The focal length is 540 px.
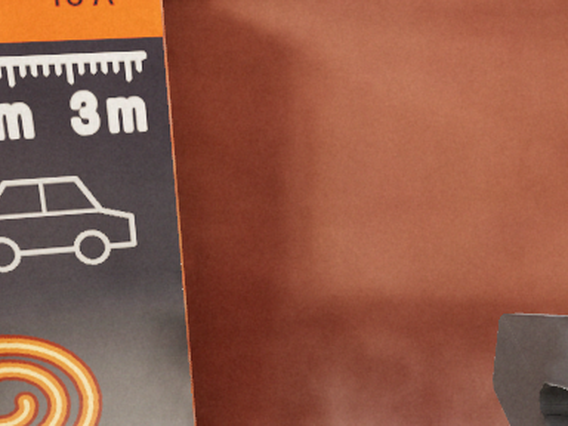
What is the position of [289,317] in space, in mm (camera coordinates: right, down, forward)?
(2, 38, 197)

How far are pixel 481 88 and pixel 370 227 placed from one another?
6.1 cm

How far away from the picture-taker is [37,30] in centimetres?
11.5

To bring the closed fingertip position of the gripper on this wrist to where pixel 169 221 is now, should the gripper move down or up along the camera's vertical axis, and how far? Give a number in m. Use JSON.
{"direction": "up", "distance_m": 0.024}

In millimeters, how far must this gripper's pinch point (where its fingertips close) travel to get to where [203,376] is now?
108

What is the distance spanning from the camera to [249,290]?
192 millimetres

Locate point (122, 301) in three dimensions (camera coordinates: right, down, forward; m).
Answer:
(-0.040, 0.022, 0.132)

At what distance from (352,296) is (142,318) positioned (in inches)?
3.53

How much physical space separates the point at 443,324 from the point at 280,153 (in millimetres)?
92

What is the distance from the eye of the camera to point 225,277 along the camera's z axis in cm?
18.9

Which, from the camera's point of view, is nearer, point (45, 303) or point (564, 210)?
point (45, 303)

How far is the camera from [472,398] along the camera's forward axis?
220 millimetres

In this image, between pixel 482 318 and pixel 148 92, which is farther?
pixel 482 318

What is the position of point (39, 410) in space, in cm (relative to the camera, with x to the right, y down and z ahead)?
(-6.2, 5.0, 13.4)

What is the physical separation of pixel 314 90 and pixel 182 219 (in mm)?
62

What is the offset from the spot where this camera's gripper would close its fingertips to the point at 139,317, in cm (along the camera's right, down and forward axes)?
(-2.9, 0.1, 3.8)

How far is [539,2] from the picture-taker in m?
0.189

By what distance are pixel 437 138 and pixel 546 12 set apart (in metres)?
0.055

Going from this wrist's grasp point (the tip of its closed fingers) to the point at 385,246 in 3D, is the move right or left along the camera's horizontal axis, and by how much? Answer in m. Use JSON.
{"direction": "right", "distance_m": 0.044}

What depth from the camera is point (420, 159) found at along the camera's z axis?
19.3 cm

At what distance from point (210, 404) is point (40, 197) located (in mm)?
110

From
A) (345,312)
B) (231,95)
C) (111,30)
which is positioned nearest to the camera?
(111,30)

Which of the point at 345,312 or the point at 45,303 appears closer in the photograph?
the point at 45,303

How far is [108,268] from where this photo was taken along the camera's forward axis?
13.0 cm

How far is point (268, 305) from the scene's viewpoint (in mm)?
195

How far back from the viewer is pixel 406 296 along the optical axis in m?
0.204

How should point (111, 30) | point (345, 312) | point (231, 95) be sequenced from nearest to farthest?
point (111, 30) → point (231, 95) → point (345, 312)
